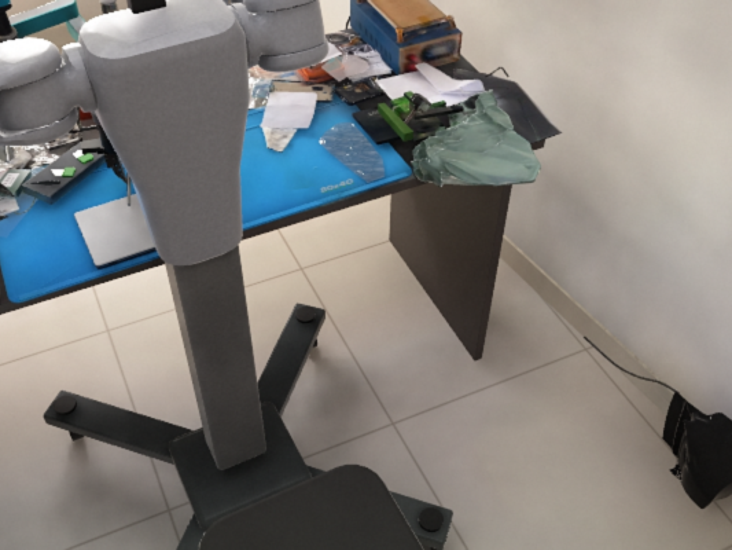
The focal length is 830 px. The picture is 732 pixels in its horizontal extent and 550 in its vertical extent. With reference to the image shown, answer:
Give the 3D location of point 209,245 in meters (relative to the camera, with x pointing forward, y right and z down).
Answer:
(1.395, -0.263, -0.050)

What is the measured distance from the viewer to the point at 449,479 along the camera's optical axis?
2.124 metres

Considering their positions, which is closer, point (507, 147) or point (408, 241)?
point (507, 147)

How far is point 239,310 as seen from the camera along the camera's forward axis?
5.101 ft

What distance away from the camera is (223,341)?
159.2 centimetres

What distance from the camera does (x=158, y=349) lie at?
7.883 ft

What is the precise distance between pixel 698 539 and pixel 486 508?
0.502 m

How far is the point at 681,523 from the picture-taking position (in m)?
2.049

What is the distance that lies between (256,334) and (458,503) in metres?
0.771

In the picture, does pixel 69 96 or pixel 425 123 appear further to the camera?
pixel 425 123

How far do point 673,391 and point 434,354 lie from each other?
0.645 metres

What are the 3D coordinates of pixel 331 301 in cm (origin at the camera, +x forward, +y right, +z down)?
(253.9, -10.5, 8.2)

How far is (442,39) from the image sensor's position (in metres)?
1.973

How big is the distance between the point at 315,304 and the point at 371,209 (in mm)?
467

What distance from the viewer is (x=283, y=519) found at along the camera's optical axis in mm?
1516

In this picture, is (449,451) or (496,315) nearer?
(449,451)

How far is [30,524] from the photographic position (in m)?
2.021
